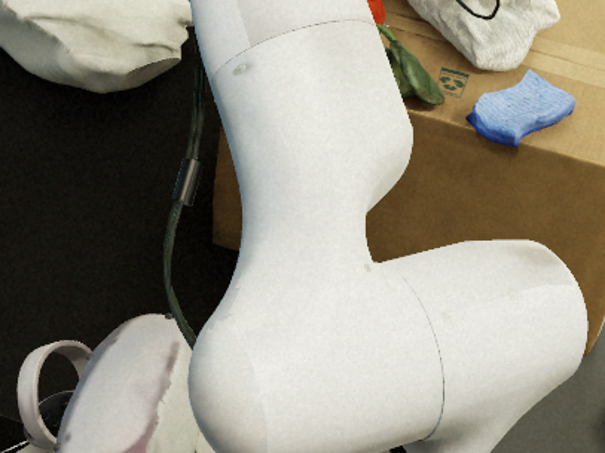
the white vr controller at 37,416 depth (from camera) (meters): 1.11
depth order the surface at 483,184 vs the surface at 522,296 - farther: surface at 483,184
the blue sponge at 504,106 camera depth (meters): 1.44
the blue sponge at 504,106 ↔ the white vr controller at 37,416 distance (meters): 0.60
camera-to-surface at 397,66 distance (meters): 1.45
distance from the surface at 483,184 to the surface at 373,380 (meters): 0.74
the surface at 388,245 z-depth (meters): 1.57
